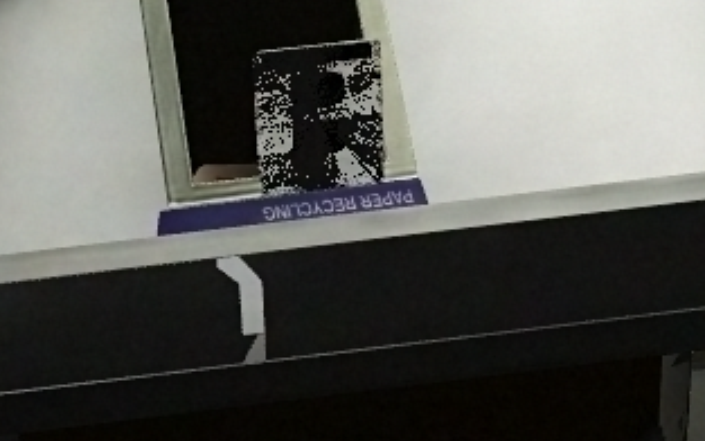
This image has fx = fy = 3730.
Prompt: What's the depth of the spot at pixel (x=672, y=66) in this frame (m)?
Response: 2.48 m.

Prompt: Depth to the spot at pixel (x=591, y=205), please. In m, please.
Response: 2.26 m.

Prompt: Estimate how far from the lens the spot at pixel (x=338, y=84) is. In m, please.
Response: 2.15 m.

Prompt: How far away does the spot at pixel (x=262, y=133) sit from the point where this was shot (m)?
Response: 2.17 m.

